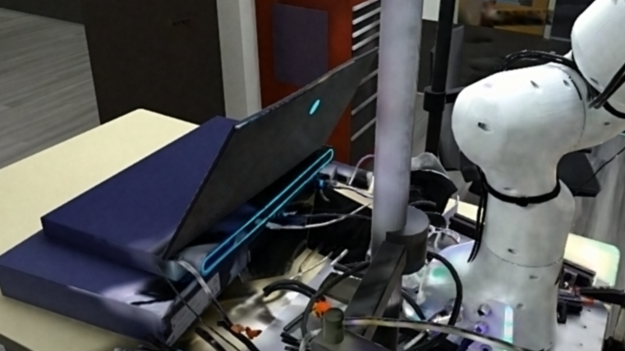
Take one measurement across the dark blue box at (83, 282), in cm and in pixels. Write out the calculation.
Physical size ≈ 31.3 cm
Edges: (0, 255), (195, 319)
Apparent size = √((195 − 0)² + (319 − 255)²) = 205 px
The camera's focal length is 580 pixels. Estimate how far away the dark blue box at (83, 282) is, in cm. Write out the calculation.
Distance from the camera = focal length × physical size ÷ apparent size = 580 × 31.3 ÷ 205 = 88.6 cm
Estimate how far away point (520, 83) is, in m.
0.634
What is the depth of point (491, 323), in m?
0.783
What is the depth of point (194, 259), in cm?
82.4
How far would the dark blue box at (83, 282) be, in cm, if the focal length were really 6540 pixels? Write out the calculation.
Distance from the camera = focal length × physical size ÷ apparent size = 6540 × 31.3 ÷ 205 = 998.5 cm
